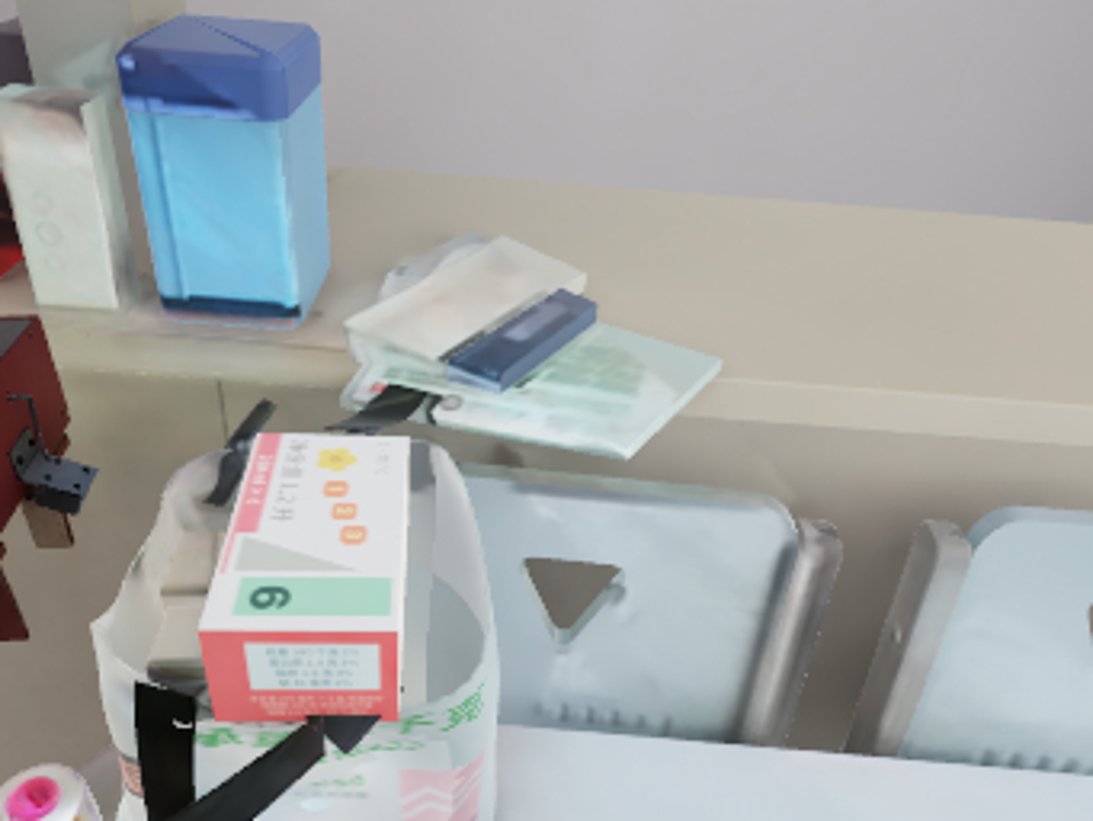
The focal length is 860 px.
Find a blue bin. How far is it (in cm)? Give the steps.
Pixel: (264, 120)
Edge pixels: (216, 16), (230, 326)
Span in the image = sqrt((230 - 216)^2 + (326 - 16)^2) = 310 px
True span: about 22.6 cm
Distance from the camera = focal length * true span / span in the image = 860 * 22.6 / 310 = 62.7 cm
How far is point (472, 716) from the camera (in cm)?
46.5
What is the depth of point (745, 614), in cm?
65.5
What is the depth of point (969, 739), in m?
0.723
